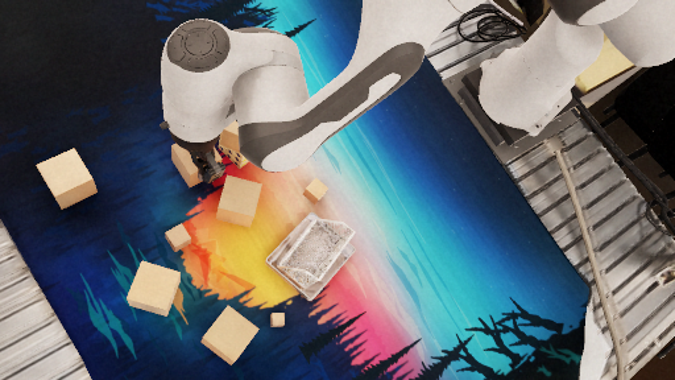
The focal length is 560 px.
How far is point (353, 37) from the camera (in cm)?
117.3
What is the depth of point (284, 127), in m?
0.656
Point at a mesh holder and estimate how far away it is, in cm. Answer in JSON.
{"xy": [301, 279], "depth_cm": 92.2}
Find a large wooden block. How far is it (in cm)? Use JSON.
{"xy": [152, 277], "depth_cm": 84.2}
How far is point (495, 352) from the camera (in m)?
1.003
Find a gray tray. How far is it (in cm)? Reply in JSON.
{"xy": [350, 248], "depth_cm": 98.7}
